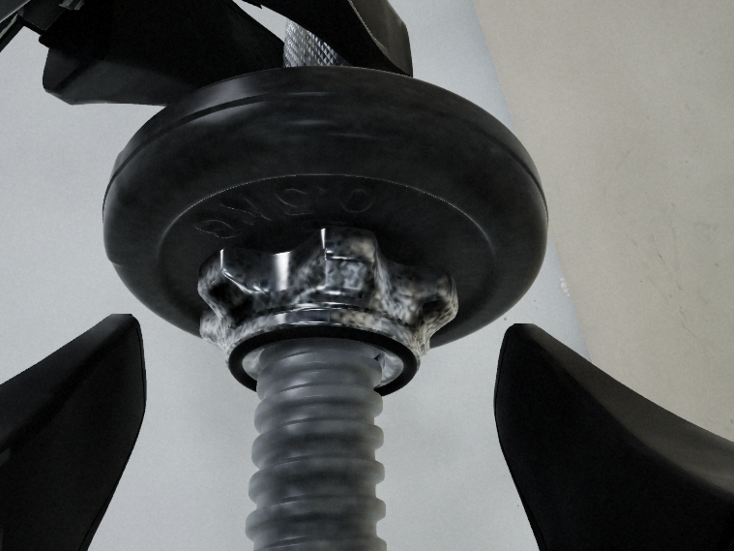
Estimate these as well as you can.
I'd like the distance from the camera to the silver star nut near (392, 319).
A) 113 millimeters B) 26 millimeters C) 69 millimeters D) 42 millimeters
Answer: A) 113 millimeters
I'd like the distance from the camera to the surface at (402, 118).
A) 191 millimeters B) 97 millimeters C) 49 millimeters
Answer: B) 97 millimeters
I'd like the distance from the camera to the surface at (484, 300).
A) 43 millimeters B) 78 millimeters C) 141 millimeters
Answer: C) 141 millimeters
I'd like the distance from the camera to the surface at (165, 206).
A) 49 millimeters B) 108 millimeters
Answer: B) 108 millimeters
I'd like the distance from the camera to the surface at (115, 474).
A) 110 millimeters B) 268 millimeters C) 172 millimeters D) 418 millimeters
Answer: A) 110 millimeters
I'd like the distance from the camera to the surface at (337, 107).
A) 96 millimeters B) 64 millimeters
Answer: A) 96 millimeters
